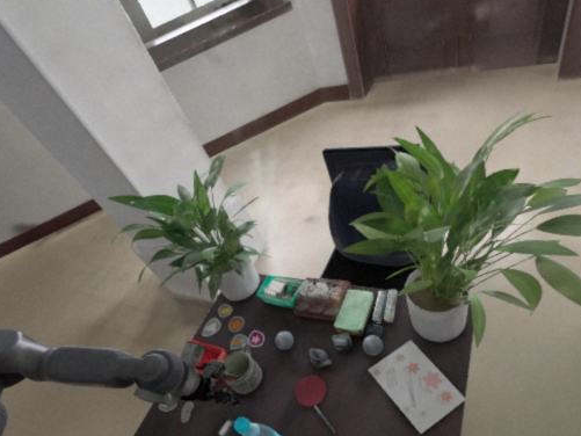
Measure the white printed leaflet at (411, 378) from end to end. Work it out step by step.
Actual span ≈ 20.5 cm
Edges: (391, 353), (442, 416)
Span in the image = sqrt((442 - 391)^2 + (416 - 353)^2) = 81 px
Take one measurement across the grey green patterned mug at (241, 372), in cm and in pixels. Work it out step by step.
Actual span ≈ 12.4 cm
Edges: (232, 353), (250, 391)
Span in the image = sqrt((250 - 232)^2 + (391 - 353)^2) = 42 px
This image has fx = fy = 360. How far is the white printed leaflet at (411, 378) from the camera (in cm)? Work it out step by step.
Distance from the camera = focal length * actual span / span in the image = 360 * 20.5 / 81 = 91.1 cm
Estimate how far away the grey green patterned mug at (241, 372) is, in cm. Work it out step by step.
Distance from the camera = focal length * actual span / span in the image = 360 * 12.4 / 42 = 106.3 cm
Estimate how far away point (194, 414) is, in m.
1.076
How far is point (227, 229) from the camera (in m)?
1.171
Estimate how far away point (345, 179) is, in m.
1.407
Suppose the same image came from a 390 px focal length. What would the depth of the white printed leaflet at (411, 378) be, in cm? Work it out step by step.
Distance from the camera = focal length * actual span / span in the image = 390 * 20.5 / 81 = 98.7 cm
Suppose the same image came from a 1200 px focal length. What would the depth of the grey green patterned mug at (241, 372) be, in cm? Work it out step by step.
Distance from the camera = focal length * actual span / span in the image = 1200 * 12.4 / 42 = 354.3 cm
